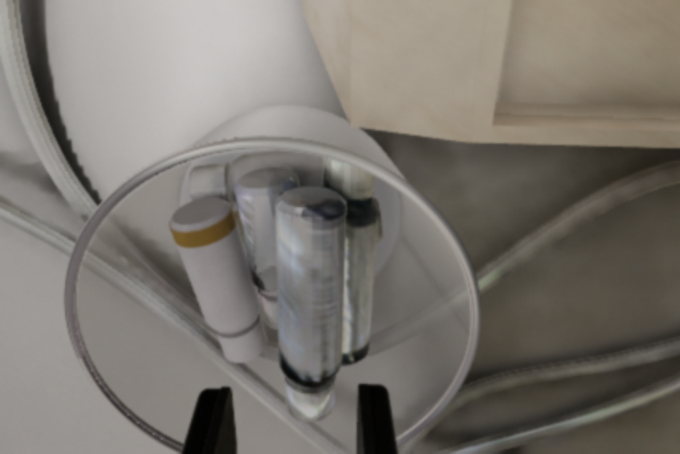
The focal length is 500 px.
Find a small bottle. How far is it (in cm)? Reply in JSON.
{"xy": [199, 225], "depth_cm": 16.1}
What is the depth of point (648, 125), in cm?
15.9
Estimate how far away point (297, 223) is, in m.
0.142
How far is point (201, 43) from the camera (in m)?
0.181
